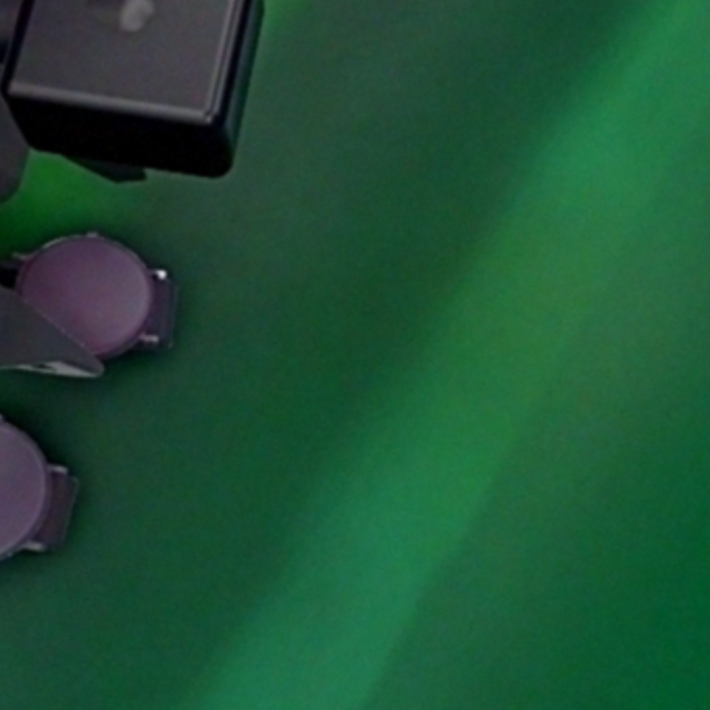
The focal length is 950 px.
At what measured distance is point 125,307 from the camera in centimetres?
31.2

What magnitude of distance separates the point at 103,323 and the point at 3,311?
86 mm

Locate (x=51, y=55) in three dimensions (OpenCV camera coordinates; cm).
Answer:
(-5.5, -5.3, 16.9)

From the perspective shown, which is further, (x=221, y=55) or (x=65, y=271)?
(x=65, y=271)

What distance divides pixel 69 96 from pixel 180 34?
23 millimetres

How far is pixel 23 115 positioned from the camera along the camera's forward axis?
6.78 inches

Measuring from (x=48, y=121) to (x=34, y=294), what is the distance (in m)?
0.143

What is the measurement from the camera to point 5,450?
0.946ft

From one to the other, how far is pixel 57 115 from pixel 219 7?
1.39 inches

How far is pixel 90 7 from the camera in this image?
0.172 meters

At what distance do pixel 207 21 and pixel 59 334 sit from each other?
11.3cm

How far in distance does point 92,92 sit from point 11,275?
0.160m

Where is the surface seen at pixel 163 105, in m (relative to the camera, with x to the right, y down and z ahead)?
(-0.034, -0.044, 0.167)

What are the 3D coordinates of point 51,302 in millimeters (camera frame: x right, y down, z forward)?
(-99, -17, 306)

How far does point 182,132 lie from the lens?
0.170 m

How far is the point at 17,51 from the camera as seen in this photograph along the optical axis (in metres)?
0.169

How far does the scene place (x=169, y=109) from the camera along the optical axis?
0.167 metres

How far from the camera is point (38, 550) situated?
290 millimetres

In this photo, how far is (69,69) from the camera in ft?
0.552
